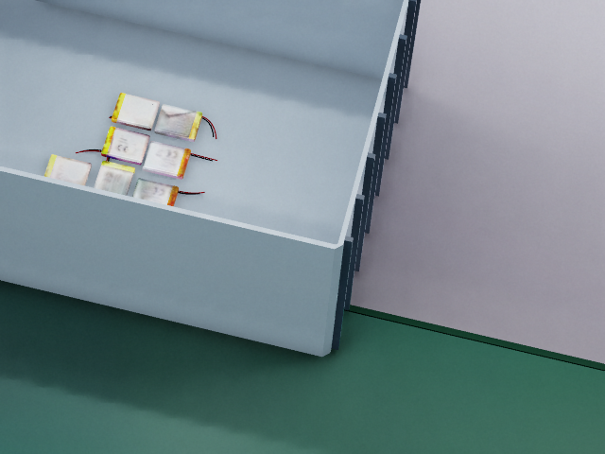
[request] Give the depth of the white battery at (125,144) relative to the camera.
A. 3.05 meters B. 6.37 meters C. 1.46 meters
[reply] C. 1.46 meters
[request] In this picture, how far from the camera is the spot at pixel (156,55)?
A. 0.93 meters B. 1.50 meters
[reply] B. 1.50 meters
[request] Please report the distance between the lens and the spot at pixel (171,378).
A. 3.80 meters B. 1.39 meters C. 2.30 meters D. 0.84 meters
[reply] B. 1.39 meters
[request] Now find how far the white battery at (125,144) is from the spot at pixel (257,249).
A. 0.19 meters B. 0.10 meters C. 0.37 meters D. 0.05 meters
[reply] A. 0.19 meters
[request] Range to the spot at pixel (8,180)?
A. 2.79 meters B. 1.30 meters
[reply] B. 1.30 meters
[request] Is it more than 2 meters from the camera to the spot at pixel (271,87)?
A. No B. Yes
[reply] A. No
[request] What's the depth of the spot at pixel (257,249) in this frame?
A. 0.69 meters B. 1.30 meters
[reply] B. 1.30 meters
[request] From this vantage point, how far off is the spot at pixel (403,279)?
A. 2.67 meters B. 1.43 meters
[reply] B. 1.43 meters
